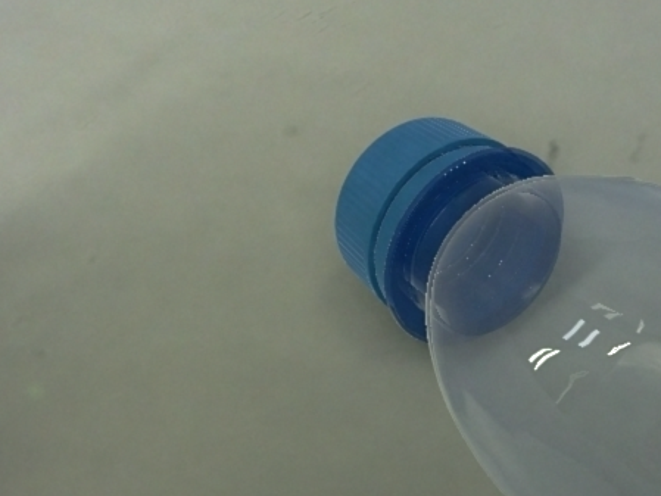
(1) The spot at (370, 147) — depth? Answer in meters. Roughly is fine.
Solution: ~0.13 metres.
(2) Is the gap between the camera and the spot at (359, 252) smaller than 0.3 metres?
Solution: Yep.
(3) Find the distance between the spot at (458, 158) and the camera. Answer in meters. Roughly is fine.
Solution: ~0.12 metres.
(4) Depth reading at the spot at (387, 246)? Answer in meters. Roughly is fine.
Solution: ~0.12 metres.
(5) Work out how far the spot at (352, 246) is from the spot at (387, 246). Answer in meters. Roughly is fine.
Solution: ~0.01 metres.
(6) The spot at (437, 130) is how far from the camera? Answer in meters. Roughly is fine.
Solution: ~0.13 metres.
(7) Is the camera more than 0.3 metres away from the spot at (352, 246)?
Solution: Nope.
(8) How far is the spot at (356, 164) from where the picture was taken? Answer in meters. Roughly is fine.
Solution: ~0.13 metres.
